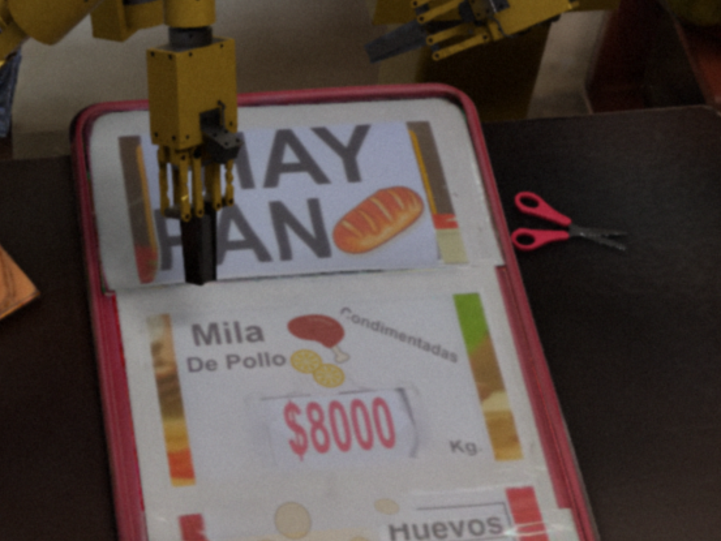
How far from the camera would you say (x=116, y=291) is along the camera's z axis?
7.244 ft

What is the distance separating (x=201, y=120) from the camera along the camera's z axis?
2.041m

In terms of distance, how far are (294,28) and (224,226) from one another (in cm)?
109.2

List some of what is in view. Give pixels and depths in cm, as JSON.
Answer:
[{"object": "pink handled scissors", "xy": [575, 232], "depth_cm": 234.5}]

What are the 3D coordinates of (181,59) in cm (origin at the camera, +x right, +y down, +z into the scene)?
(-16.8, -19.8, 200.7)

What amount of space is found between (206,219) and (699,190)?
62.4cm

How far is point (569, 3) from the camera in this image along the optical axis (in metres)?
2.303

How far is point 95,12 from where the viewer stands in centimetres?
233.1

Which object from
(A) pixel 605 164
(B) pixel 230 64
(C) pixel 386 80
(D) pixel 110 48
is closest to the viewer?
(B) pixel 230 64

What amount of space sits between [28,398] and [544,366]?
0.526 m

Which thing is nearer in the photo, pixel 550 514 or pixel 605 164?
pixel 550 514

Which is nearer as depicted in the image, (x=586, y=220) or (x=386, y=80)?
(x=586, y=220)

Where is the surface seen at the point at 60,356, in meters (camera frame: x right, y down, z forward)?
(-0.303, 0.087, 2.160)

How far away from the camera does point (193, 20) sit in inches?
79.13

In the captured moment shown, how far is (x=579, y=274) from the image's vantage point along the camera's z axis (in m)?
2.315

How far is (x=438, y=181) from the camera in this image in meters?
2.358

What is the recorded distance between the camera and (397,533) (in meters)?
2.058

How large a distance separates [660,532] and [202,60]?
25.31 inches
